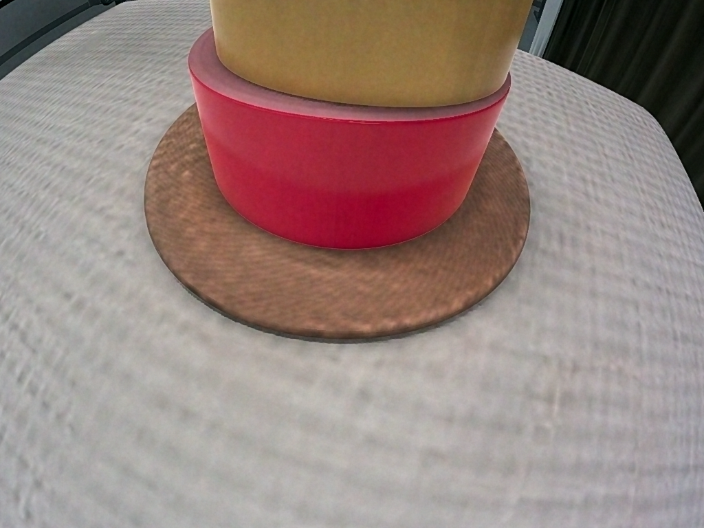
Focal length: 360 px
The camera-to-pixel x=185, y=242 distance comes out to 105 millimeters.
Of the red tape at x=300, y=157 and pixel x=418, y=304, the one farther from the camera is pixel x=418, y=304.
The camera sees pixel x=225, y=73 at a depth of 79 millimeters.
